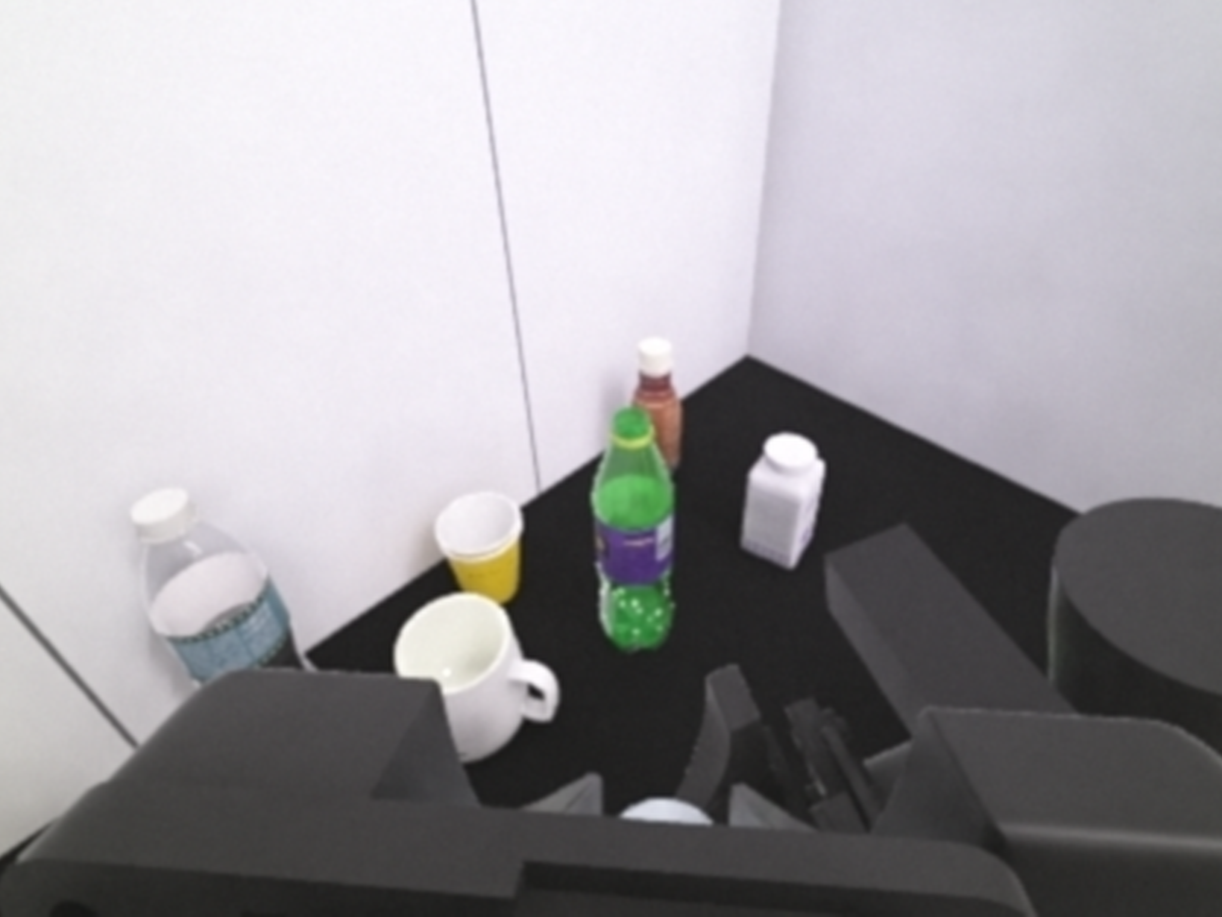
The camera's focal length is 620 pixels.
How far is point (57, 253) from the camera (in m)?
0.34
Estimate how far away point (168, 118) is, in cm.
35.3
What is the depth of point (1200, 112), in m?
0.49
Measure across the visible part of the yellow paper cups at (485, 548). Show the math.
Real size ≈ 6.8 cm
Opposite edges: (440, 546), (518, 550)
Size in the image = √((518 - 440)² + (550 - 546)²) = 78 px
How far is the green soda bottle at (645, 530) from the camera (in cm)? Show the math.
Real size ≈ 6.0 cm
Opposite edges: (594, 530), (674, 530)
Size in the image = 674 - 594 = 80 px
Depth = focal length × real size / size in the image = 620 × 6.0 / 80 = 46.5 cm
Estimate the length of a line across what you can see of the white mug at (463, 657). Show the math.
Real size ≈ 11.5 cm
Opposite edges: (426, 606), (515, 730)
Size in the image = √((515 - 426)² + (730 - 606)²) = 153 px
